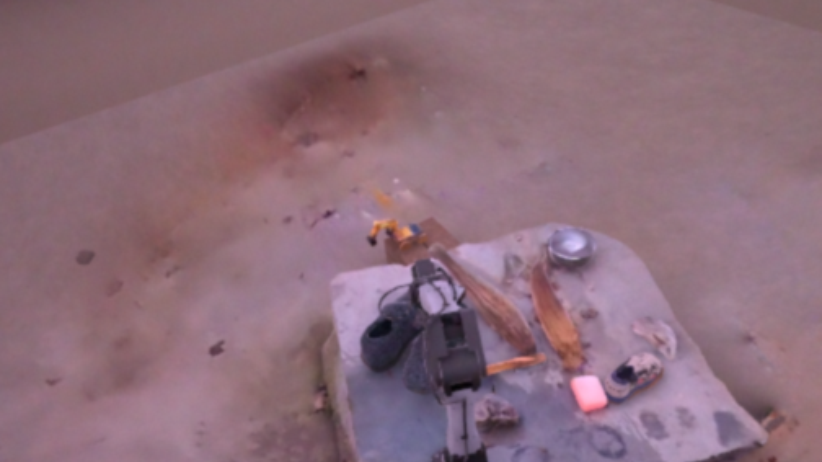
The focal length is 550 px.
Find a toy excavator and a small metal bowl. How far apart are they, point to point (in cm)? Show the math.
Toy excavator: pixel (398, 235), depth ~ 200.5 cm
Small metal bowl: pixel (583, 247), depth ~ 169.3 cm
Difference in the image plane ~ 57.5 cm
Depth difference = 200.5 - 169.3 = 31.2 cm
Distance = sqrt(difference in the image plane**2 + depth difference**2) = sqrt(57.5**2 + 31.2**2) = 65.4 cm
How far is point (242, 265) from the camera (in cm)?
228.8
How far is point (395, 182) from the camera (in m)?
2.589
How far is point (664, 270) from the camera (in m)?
2.024
